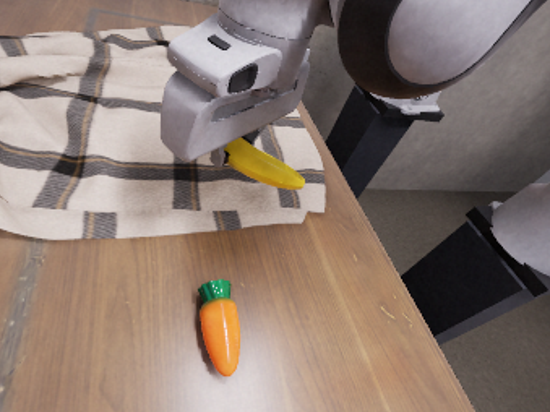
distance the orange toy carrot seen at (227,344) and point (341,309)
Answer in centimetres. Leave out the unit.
16.5
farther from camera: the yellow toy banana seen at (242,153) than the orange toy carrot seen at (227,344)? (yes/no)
yes
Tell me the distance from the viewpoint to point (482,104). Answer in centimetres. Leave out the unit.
173.7
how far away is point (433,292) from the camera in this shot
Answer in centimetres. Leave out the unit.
69.1
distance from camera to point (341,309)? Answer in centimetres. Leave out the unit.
40.2
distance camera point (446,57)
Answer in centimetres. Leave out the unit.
17.4
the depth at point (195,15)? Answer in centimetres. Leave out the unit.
90.6
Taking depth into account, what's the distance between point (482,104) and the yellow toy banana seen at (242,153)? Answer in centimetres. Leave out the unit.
187.5
